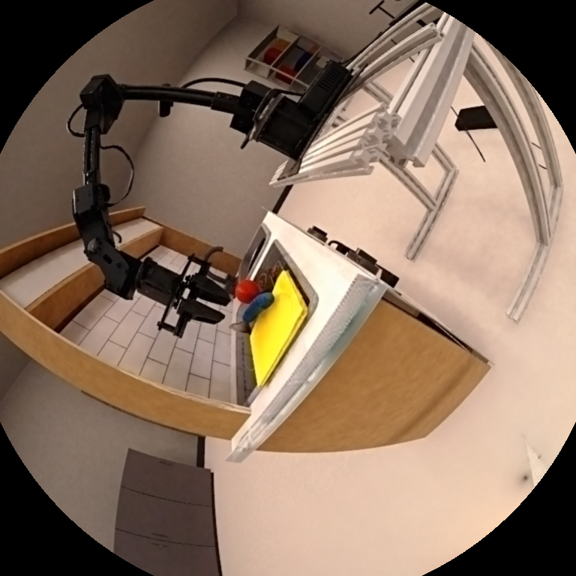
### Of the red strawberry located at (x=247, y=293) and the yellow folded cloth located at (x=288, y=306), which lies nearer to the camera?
the yellow folded cloth

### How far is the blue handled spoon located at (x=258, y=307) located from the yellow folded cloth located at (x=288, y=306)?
about 2.5 in

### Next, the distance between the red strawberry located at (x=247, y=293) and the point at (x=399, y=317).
about 9.1 in

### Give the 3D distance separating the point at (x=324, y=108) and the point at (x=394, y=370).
about 14.8 in

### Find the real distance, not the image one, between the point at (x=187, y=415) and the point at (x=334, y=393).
about 6.8 in

